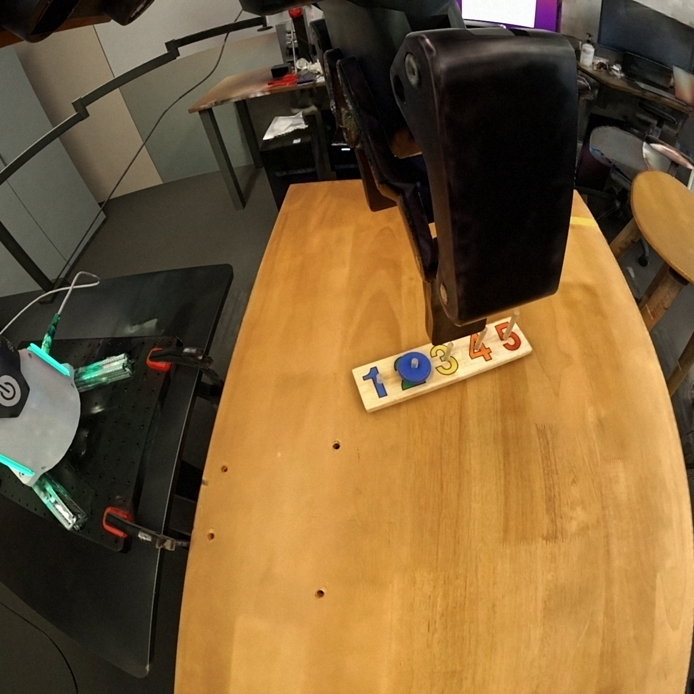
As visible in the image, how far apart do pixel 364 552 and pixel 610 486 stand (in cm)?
28.0

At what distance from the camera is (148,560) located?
31.3cm

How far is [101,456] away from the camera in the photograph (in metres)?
0.376

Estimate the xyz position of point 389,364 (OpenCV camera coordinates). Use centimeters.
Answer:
(4.9, 2.0, 40.6)

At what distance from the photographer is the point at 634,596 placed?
225 millimetres

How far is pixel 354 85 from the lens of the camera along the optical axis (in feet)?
0.246

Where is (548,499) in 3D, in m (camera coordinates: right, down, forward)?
(0.212, 0.159, 0.308)

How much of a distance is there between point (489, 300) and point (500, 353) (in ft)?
1.183

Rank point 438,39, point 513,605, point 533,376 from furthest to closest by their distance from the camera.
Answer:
point 533,376 > point 513,605 > point 438,39

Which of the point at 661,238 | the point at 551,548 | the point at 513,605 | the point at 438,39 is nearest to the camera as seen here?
the point at 438,39

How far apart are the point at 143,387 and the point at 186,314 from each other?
0.134m

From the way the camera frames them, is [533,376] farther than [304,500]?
Yes

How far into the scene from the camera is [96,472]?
0.364 meters

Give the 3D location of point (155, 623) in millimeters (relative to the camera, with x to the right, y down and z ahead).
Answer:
(-221, 321, 282)

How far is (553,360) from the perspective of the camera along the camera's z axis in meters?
0.393

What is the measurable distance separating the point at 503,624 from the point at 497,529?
4.03 inches

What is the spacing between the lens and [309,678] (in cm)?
23.9

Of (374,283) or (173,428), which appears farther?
(374,283)

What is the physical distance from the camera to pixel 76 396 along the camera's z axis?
1.235ft

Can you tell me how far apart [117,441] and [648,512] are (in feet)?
2.153

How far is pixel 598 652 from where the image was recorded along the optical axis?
0.663 feet

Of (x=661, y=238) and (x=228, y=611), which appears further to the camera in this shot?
(x=661, y=238)

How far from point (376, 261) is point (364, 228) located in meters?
0.083
